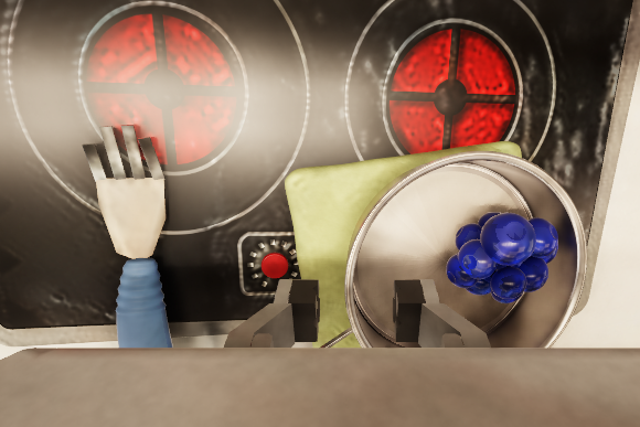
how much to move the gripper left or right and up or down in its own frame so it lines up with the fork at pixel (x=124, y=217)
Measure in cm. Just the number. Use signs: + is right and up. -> (-9.2, 2.3)
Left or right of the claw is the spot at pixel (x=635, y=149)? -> right
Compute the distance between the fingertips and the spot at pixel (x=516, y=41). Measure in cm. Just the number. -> 12.3
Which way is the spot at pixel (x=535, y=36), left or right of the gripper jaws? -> right
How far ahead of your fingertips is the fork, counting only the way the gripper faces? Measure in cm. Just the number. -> 1.9
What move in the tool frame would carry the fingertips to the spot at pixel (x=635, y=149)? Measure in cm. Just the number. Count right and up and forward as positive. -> (13.3, 3.6, 6.6)
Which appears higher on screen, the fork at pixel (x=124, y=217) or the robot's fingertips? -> the fork at pixel (x=124, y=217)
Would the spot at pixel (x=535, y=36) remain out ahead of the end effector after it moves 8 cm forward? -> no
